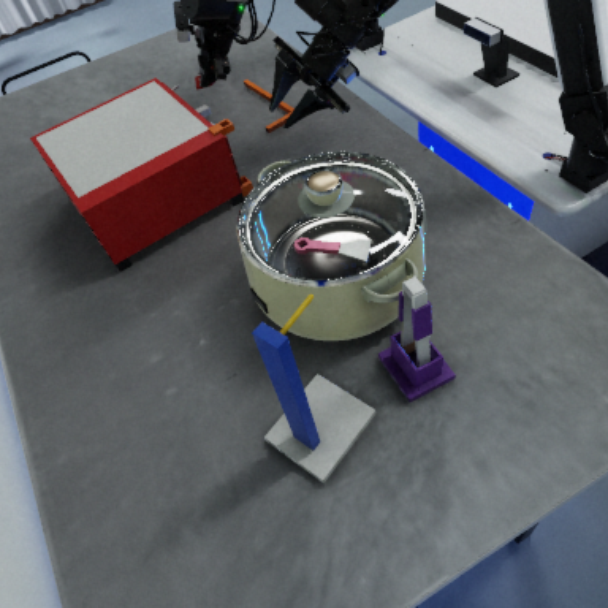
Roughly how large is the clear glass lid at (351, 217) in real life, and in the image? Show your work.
Physical size: about 23.5 cm
Endpoints: (237, 217), (422, 217)
Size in pixels = 422 - 237 = 185 px
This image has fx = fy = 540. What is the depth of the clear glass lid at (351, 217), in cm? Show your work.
Distance = focal length * physical size / size in pixels = 540 * 23.5 / 185 = 68.6 cm
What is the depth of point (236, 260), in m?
0.848
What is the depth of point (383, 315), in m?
0.682
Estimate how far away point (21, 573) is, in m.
0.541
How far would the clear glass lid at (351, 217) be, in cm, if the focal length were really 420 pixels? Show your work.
Distance = focal length * physical size / size in pixels = 420 * 23.5 / 185 = 53.4 cm
